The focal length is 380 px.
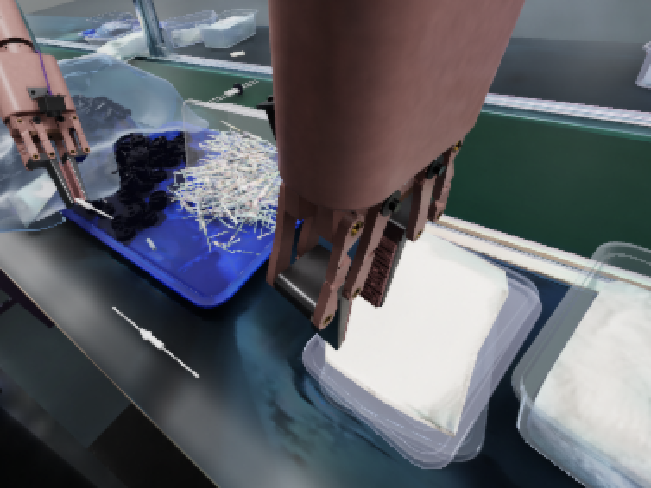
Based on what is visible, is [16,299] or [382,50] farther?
[16,299]

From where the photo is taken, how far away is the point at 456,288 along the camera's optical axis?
0.38 metres

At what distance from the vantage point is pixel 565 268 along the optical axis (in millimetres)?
425

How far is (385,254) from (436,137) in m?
0.09

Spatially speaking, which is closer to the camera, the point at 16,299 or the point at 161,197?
the point at 161,197

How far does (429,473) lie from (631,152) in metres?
0.52

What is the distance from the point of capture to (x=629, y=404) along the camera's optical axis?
0.30 meters

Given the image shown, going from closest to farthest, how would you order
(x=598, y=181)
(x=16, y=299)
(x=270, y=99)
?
1. (x=270, y=99)
2. (x=598, y=181)
3. (x=16, y=299)

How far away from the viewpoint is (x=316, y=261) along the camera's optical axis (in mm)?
172

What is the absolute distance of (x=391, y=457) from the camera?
0.31 metres

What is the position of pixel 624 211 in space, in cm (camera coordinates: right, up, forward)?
(32.7, 4.4, 49.7)

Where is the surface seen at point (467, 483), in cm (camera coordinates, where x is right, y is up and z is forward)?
(8.8, -15.7, 29.7)

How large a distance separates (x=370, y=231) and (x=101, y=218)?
0.49 metres

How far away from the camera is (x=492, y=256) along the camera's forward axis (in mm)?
439

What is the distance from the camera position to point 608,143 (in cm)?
59.8

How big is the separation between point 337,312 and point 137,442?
71.4 centimetres

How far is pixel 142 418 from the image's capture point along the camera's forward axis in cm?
73.7
